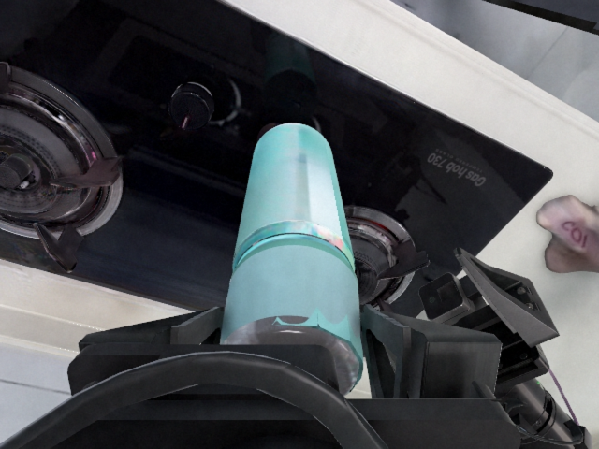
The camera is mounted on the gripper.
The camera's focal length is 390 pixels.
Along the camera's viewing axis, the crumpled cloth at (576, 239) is 0.503 m out.
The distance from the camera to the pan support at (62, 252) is 0.444 m.
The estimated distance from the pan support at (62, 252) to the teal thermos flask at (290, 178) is 0.345 m.
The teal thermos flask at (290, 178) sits 0.234 m from the camera.
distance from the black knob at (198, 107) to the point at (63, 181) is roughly 0.160 m
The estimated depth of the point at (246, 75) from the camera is 0.381 m.
